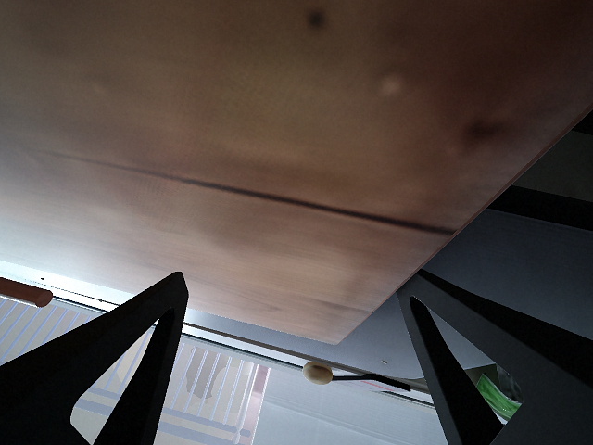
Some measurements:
Q: Give me the depth of pixel column 365, row 355.
A: That's 33.8 centimetres.
Q: how far away is the smartphone @ column 379, row 381 from the camera in this shot
A: It's about 42.2 centimetres away.
Q: is pixel column 581, row 209 further away than 7.1 centimetres from cam
(Y/N)
A: Y
Q: closest to cam between pixel column 444, row 312 and pixel column 325, row 304?
A: Should be pixel column 444, row 312.
Q: Can you tell how far pixel column 121, row 114 is from the camera?
A: It's about 6.0 centimetres away.
Q: Could you check which is nearer to the camera, pixel column 198, row 318 or pixel column 518, row 262?
A: Should be pixel column 518, row 262.
Q: Report the point-to-point distance between pixel column 198, row 318 and the smartphone @ column 379, row 381.
A: Somewhere around 29.2 centimetres.
